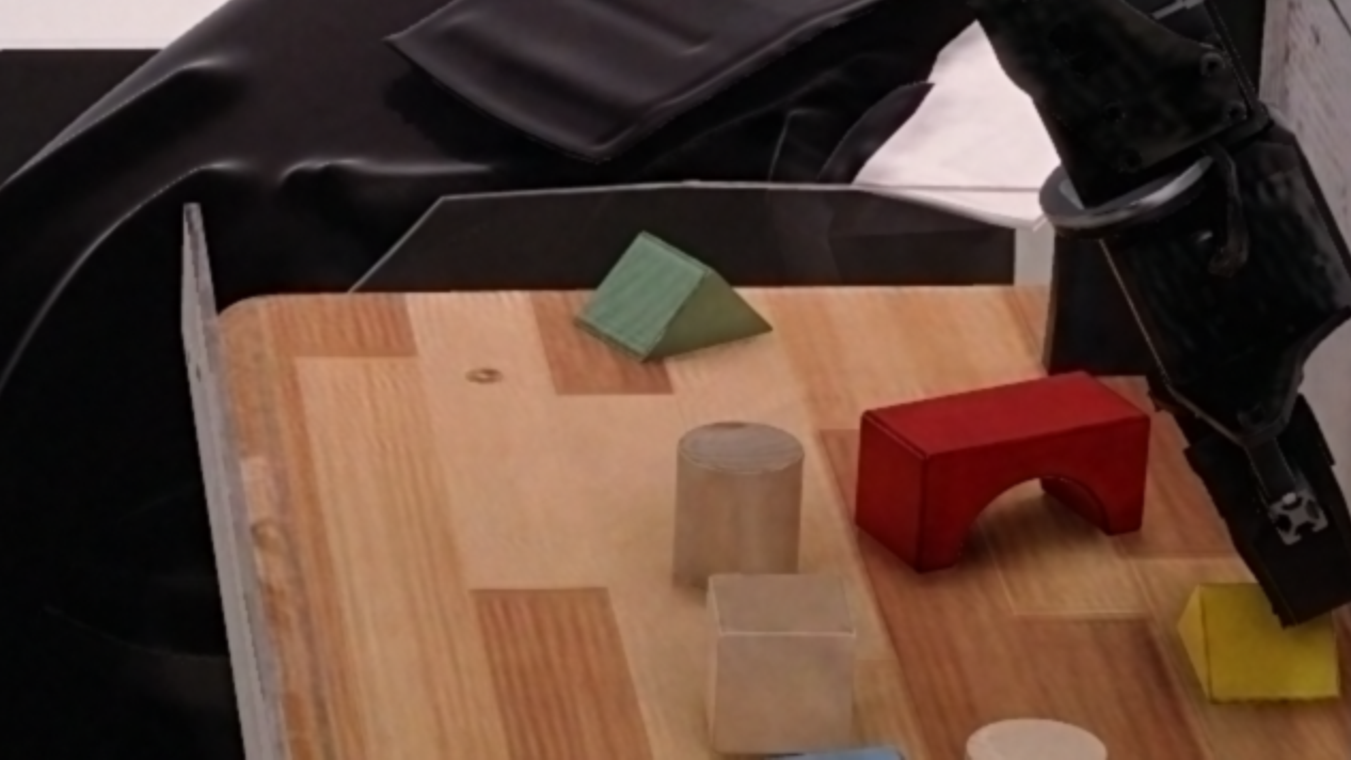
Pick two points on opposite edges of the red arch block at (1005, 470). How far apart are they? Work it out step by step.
Actual size ≈ 6.8 cm
Edges: (855, 498), (1148, 445)
Apparent size = √((1148 - 855)² + (498 - 445)²) = 298 px
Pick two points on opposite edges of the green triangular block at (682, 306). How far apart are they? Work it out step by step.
Actual size ≈ 2.6 cm
Edges: (651, 360), (706, 266)
Apparent size = √((706 - 651)² + (360 - 266)²) = 109 px
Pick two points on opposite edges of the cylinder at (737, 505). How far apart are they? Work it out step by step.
Actual size ≈ 2.8 cm
Edges: (674, 502), (800, 508)
Apparent size = √((800 - 674)² + (508 - 502)²) = 126 px
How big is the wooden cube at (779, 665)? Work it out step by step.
Actual size ≈ 4.0 cm
Edges: (779, 574), (779, 753)
Apparent size = 753 - 574 = 179 px
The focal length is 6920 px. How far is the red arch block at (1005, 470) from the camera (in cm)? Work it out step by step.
Depth = focal length × actual size / apparent size = 6920 × 6.8 / 298 = 157.9 cm
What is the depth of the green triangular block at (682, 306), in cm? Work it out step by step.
Depth = focal length × actual size / apparent size = 6920 × 2.6 / 109 = 165.1 cm
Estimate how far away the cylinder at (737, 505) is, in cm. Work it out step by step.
Depth = focal length × actual size / apparent size = 6920 × 2.8 / 126 = 153.8 cm
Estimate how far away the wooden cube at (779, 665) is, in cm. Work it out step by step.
Depth = focal length × actual size / apparent size = 6920 × 4.0 / 179 = 154.6 cm
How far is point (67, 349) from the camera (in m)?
1.796
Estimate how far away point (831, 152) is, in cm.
191.2
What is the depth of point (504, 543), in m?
1.574
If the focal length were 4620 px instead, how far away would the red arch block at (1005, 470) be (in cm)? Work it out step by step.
Depth = focal length × actual size / apparent size = 4620 × 6.8 / 298 = 105.4 cm
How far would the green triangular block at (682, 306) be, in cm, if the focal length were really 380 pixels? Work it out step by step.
Depth = focal length × actual size / apparent size = 380 × 2.6 / 109 = 9.1 cm
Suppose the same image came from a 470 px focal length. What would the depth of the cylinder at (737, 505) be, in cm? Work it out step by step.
Depth = focal length × actual size / apparent size = 470 × 2.8 / 126 = 10.4 cm
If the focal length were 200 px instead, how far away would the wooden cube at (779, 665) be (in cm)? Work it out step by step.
Depth = focal length × actual size / apparent size = 200 × 4.0 / 179 = 4.5 cm
